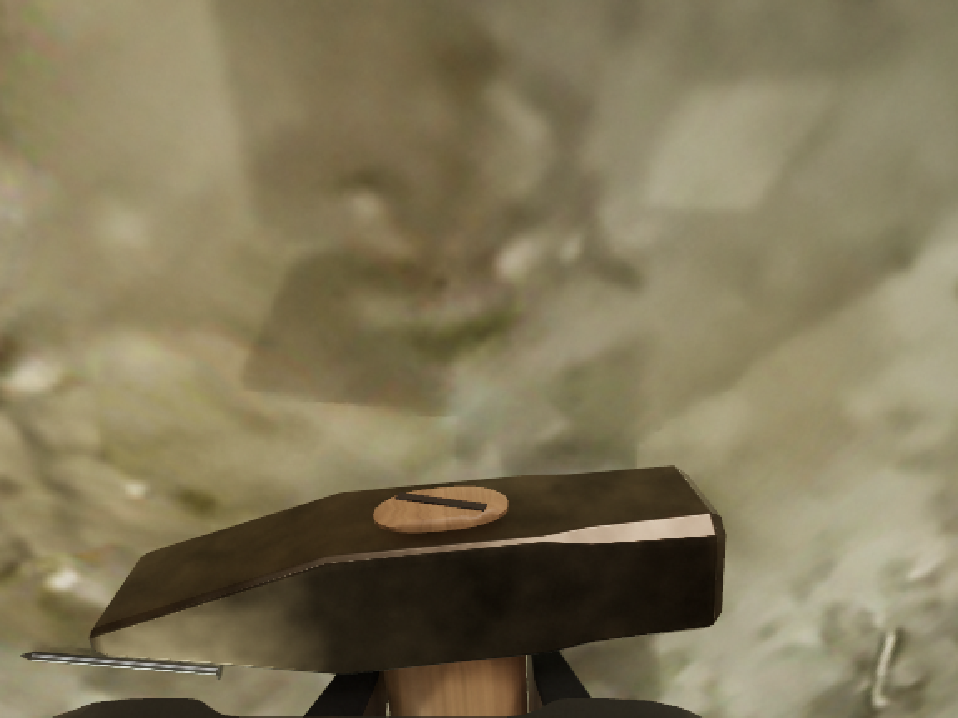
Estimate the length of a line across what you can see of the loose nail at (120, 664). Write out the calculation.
Physical span ≈ 4.9 cm
Edges: (23, 657), (222, 672)
Span in pixels = √((222 − 23)² + (672 − 657)²) = 200 px
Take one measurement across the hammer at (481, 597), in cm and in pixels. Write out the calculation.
Physical span ≈ 10.4 cm
Edges: (95, 623), (723, 582)
Span in pixels = √((723 − 95)² + (623 − 582)²) = 629 px
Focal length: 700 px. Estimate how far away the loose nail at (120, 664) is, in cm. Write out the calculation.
Depth = focal length × physical span ÷ span in pixels = 700 × 4.9 ÷ 200 = 17.2 cm
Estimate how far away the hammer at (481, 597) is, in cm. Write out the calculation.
Depth = focal length × physical span ÷ span in pixels = 700 × 10.4 ÷ 629 = 11.6 cm
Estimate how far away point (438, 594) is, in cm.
11.5
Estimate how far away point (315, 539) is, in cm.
11.9
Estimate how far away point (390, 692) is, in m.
0.130
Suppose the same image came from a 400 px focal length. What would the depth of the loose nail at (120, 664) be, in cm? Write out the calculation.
Depth = focal length × physical span ÷ span in pixels = 400 × 4.9 ÷ 200 = 9.8 cm
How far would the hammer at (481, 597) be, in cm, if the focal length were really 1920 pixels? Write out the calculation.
Depth = focal length × physical span ÷ span in pixels = 1920 × 10.4 ÷ 629 = 31.7 cm
